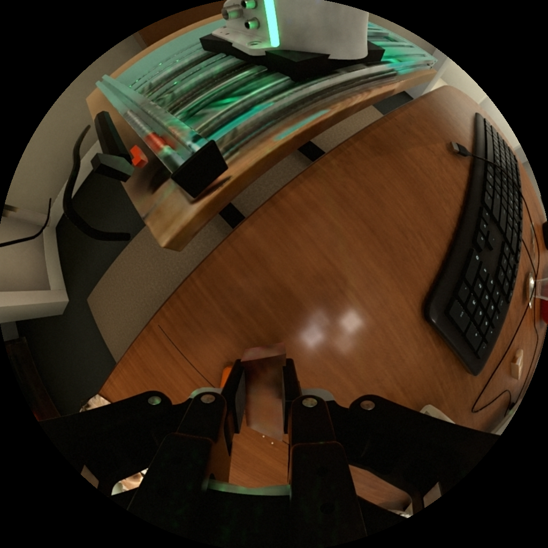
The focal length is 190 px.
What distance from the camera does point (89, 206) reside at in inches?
38.78

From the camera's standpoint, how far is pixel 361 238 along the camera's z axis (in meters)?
0.132

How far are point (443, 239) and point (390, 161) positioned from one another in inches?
3.42

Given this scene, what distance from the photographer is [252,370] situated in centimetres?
8.4

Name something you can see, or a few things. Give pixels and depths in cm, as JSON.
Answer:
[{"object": "black keyboard", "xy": [476, 251], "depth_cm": 10.8}, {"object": "reddish-brown block", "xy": [267, 367], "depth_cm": 8.4}]

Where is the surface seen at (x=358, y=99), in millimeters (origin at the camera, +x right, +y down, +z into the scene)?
(110, -227, 158)

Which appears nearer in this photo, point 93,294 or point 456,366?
point 456,366

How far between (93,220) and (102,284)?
0.528 meters

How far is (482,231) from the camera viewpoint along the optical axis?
0.107 m

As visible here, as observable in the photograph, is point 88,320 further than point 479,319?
Yes

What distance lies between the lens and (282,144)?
6.54 inches

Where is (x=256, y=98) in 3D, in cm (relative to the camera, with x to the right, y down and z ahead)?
(-1.7, -16.8, 12.9)

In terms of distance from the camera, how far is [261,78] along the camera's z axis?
0.122 meters

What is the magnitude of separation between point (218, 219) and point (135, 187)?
2.531 ft

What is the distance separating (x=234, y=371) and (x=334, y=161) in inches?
6.42

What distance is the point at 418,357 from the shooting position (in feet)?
0.414

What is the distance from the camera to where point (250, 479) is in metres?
0.131

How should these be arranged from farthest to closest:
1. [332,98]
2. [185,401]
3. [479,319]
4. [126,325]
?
[126,325]
[332,98]
[479,319]
[185,401]
